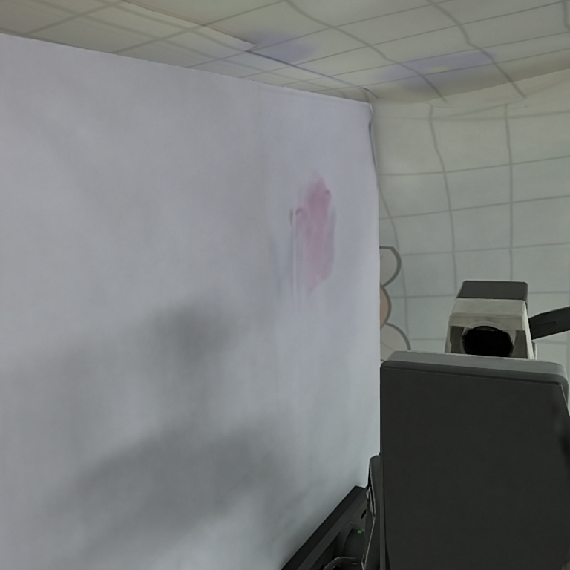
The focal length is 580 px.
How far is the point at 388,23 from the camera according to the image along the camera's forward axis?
0.404 m

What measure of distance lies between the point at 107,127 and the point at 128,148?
1.8 cm

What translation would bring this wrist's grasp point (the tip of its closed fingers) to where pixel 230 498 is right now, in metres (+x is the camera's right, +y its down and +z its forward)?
(-0.041, 0.117, 0.351)

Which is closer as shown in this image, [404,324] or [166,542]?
[166,542]

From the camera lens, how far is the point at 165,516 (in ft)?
1.244

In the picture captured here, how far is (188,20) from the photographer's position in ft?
1.175

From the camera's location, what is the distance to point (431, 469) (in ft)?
0.560

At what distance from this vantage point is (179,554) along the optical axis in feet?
1.295

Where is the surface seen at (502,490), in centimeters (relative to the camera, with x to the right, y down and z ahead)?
(6.2, 5.8, 16.3)

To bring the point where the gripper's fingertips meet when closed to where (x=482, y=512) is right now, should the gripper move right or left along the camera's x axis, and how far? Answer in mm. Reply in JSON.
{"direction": "right", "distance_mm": 58}

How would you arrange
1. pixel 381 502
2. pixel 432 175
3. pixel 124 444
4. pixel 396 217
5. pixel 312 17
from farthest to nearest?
pixel 396 217 > pixel 432 175 > pixel 312 17 > pixel 124 444 > pixel 381 502

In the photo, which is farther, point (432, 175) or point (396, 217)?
point (396, 217)

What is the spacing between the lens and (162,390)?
0.369m

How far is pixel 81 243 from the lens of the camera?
1.000 feet

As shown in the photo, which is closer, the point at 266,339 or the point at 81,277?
the point at 81,277

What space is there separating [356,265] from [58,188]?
1.311 feet

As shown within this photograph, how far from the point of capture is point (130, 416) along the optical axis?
0.346 metres

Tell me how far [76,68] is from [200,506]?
11.70 inches

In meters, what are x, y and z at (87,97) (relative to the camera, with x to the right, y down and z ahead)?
(-0.104, -0.098, 0.302)

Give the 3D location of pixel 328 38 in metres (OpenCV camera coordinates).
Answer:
(0.032, -0.183, 0.427)

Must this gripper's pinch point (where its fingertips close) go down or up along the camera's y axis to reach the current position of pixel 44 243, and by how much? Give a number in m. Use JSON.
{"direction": "up", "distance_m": 0.069}

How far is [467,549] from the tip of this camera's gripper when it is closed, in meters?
0.097

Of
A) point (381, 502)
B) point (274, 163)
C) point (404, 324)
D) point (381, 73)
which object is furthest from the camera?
point (404, 324)

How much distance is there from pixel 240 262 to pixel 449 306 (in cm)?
45.1

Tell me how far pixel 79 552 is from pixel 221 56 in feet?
1.149

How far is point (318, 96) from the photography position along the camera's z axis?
53.2 cm

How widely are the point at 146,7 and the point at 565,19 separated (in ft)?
1.010
